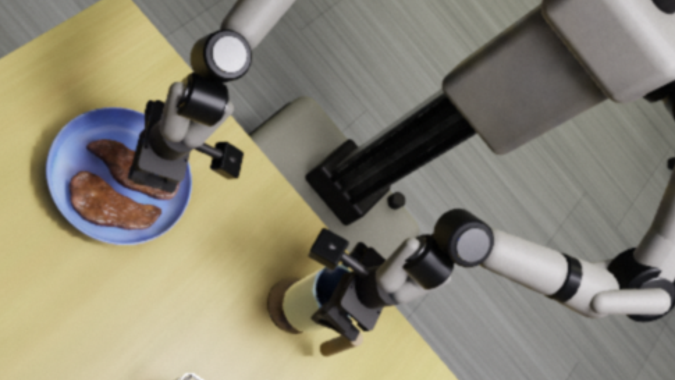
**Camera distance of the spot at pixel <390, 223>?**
Approx. 7.1 feet.

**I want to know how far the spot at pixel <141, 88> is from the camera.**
Approx. 4.4 feet.

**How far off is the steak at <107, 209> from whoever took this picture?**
Approx. 4.1 feet.

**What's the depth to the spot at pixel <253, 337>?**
Approx. 4.3 feet.

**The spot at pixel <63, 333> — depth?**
Approx. 3.9 feet.

